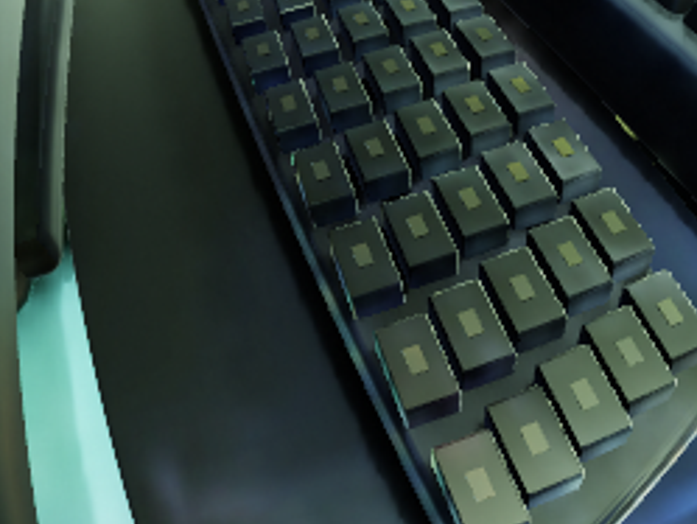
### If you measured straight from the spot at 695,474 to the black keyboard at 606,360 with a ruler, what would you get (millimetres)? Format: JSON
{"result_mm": 26}

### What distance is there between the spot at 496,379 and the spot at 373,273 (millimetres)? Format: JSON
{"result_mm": 19}

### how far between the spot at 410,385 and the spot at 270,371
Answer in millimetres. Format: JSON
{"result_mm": 32}

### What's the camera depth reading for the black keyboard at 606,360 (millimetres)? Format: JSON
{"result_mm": 70}

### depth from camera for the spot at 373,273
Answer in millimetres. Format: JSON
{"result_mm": 81}

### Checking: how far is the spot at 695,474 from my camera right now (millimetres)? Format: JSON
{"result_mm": 80}

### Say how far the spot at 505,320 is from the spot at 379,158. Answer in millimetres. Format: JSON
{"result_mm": 29}

